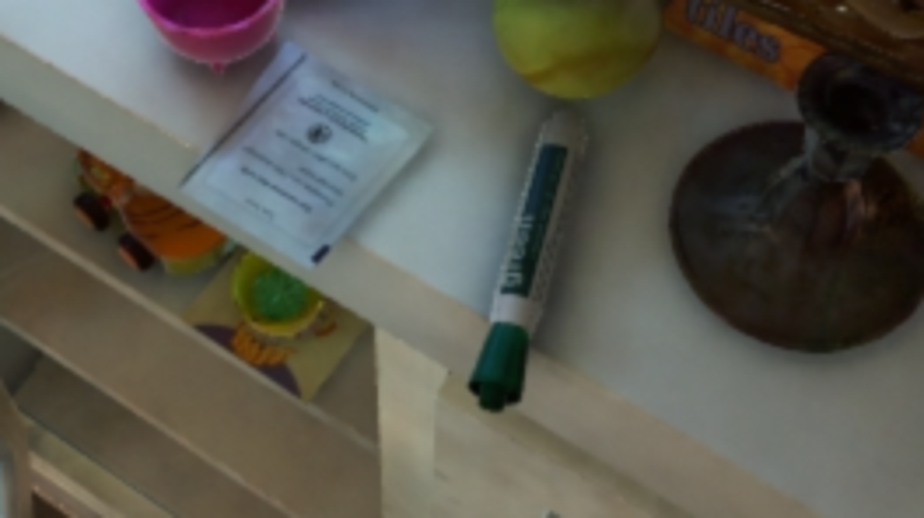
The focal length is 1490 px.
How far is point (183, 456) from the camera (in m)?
1.518
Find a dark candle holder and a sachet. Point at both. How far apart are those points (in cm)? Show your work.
Dark candle holder: at (761, 253), depth ≈ 52.6 cm
Sachet: at (306, 117), depth ≈ 57.3 cm
Gap in the image plane ≈ 17.0 cm
Depth gap = 57.3 − 52.6 = 4.7 cm
Total distance = √(gap in the image plane² + depth gap²) = √(17.0² + 4.7²) = 17.6 cm
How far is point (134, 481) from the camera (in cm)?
150.7
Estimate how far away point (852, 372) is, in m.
0.518
